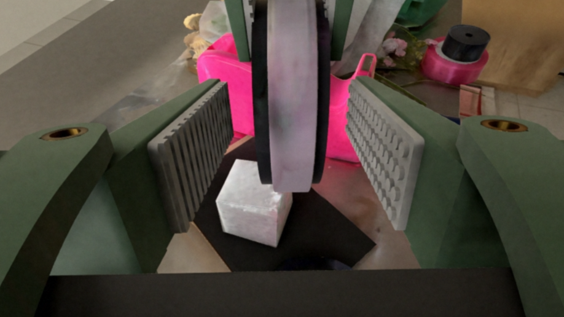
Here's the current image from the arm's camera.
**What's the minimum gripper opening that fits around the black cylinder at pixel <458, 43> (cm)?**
My estimate is 5.0 cm.

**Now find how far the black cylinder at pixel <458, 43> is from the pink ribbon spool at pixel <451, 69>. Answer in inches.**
About 1.1 in.

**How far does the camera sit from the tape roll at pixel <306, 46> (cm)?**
Around 10.1 cm.

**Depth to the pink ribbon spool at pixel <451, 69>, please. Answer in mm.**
Roughly 377 mm.

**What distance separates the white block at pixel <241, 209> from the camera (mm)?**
Around 226 mm.

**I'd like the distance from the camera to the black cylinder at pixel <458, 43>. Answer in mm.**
About 365 mm from the camera.

